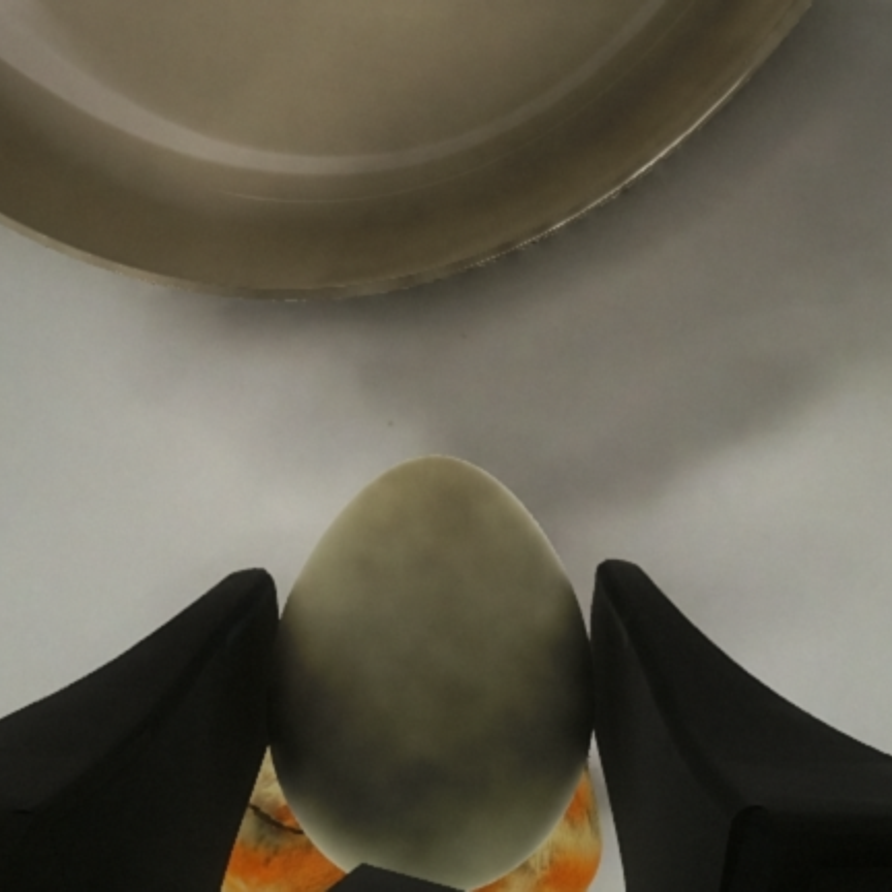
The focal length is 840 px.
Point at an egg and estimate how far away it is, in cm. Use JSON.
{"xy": [370, 703], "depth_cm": 9.9}
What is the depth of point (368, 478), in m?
0.200
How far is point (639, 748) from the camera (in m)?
0.096
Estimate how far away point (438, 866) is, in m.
0.103
